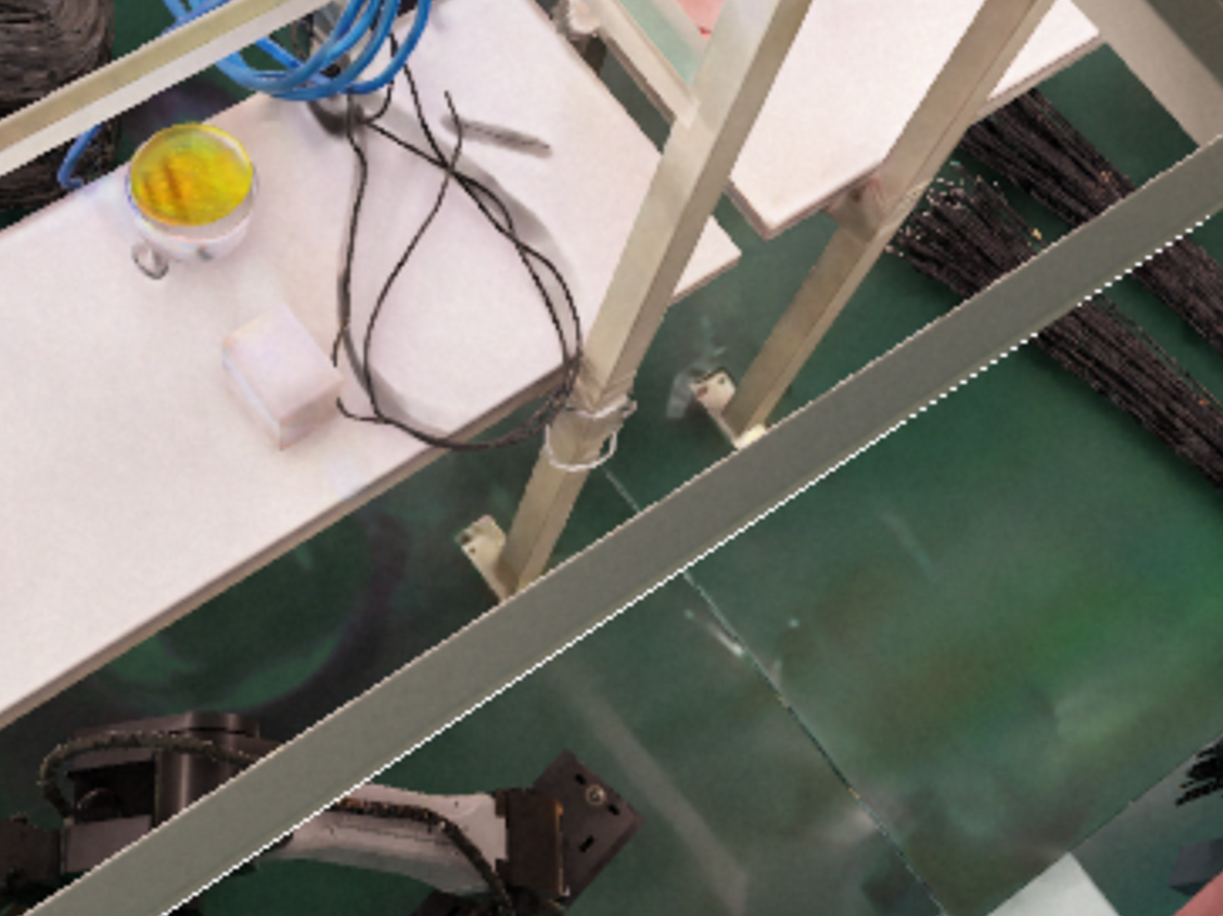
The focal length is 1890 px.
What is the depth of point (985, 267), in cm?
181.5
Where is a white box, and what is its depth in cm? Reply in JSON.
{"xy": [281, 358], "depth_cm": 119.8}
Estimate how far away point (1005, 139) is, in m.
1.88
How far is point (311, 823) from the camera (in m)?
1.18
